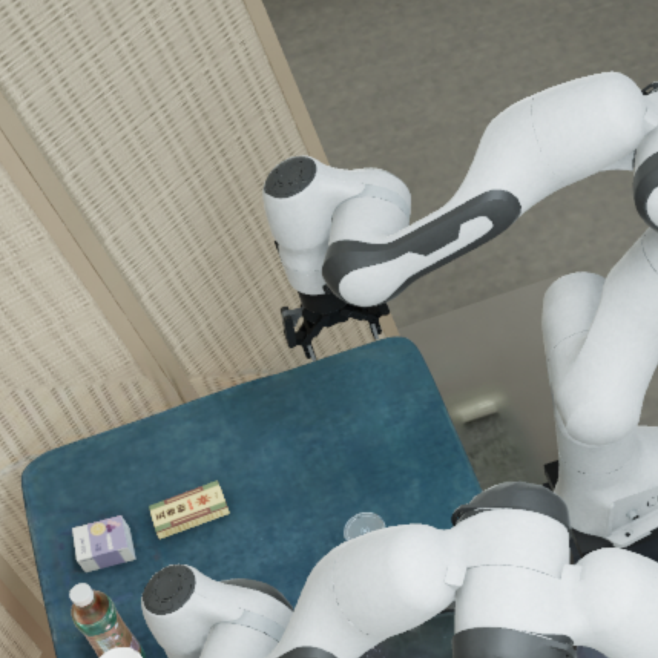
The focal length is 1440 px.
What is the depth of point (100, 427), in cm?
264.6
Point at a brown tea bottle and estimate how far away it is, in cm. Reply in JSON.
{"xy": [114, 632], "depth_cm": 205.2}
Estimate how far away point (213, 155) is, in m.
2.45
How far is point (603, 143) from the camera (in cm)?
160.3
